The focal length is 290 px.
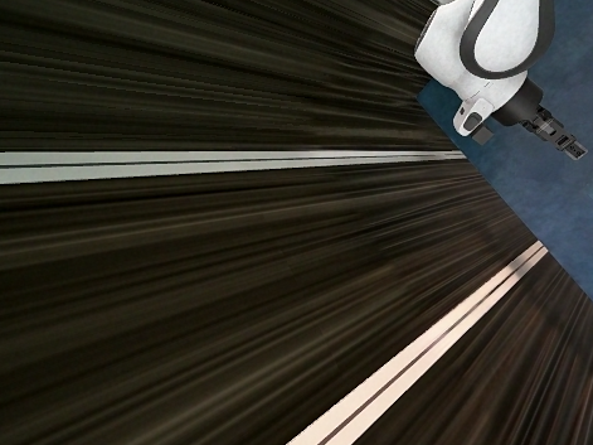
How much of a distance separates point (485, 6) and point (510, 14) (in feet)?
0.10

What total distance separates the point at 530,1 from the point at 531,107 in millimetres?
208

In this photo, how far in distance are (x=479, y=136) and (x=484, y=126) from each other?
18 mm

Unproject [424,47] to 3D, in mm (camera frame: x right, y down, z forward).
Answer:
(215, -281, 455)

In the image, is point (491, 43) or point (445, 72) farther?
point (445, 72)

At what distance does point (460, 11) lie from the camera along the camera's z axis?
0.42m

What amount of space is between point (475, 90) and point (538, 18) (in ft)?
0.51

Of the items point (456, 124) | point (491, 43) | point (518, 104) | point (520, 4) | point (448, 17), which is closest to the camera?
point (520, 4)

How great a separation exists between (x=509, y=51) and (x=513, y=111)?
0.17 metres

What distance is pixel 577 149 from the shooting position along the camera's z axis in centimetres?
45.6

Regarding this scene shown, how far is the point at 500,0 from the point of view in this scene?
1.039 feet

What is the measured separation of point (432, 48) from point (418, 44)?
0.083 ft

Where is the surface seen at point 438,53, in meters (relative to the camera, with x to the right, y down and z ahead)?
(0.235, -0.269, 0.450)

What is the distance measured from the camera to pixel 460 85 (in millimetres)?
473

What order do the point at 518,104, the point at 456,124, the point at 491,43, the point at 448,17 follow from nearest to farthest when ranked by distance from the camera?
1. the point at 491,43
2. the point at 448,17
3. the point at 518,104
4. the point at 456,124

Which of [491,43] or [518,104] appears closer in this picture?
[491,43]

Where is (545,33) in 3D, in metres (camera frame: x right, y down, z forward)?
(0.295, -0.220, 0.319)

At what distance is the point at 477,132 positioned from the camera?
1.617 feet

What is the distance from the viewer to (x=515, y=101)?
1.498ft

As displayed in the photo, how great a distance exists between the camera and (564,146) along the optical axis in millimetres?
445

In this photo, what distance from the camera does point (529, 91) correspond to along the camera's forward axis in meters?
0.45

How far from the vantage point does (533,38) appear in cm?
32.1

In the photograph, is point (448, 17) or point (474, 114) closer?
point (448, 17)
